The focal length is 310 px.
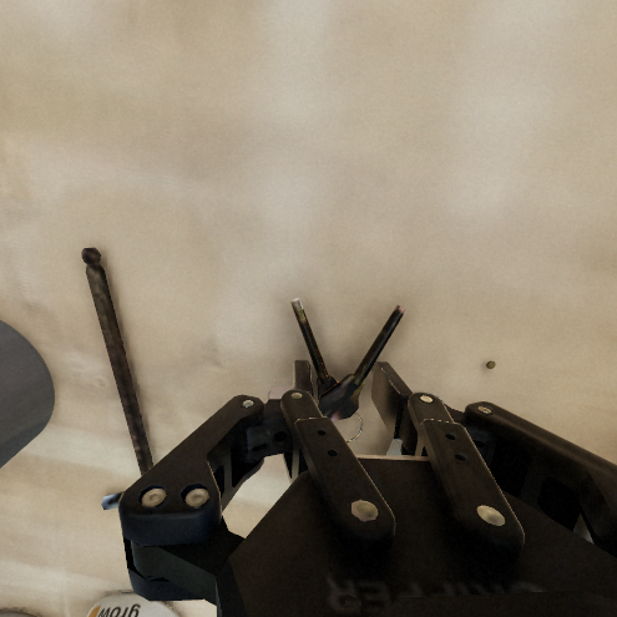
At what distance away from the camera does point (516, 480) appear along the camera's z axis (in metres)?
0.112

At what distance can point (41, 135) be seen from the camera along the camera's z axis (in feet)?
0.449

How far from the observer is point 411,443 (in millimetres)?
122

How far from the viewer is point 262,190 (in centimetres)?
15.1

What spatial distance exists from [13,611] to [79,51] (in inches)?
15.06

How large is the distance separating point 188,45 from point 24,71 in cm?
7.3

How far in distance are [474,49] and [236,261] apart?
0.132 metres

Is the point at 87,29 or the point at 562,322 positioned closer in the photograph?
the point at 87,29

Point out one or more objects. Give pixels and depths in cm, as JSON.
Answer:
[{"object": "thin black stick", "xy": [87, 257], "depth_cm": 14.2}]

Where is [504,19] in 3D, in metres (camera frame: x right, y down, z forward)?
(0.075, -0.113, 0.145)

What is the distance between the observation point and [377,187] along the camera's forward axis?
155 mm

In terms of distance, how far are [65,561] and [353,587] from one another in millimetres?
273

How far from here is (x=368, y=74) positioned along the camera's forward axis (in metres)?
0.145

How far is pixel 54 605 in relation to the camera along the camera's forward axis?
20.6 cm

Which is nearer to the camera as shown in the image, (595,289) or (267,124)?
(267,124)

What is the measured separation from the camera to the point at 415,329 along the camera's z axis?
173 mm

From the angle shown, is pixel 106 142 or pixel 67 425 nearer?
pixel 106 142

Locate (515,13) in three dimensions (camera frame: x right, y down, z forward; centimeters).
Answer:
(7.9, -11.5, 14.5)
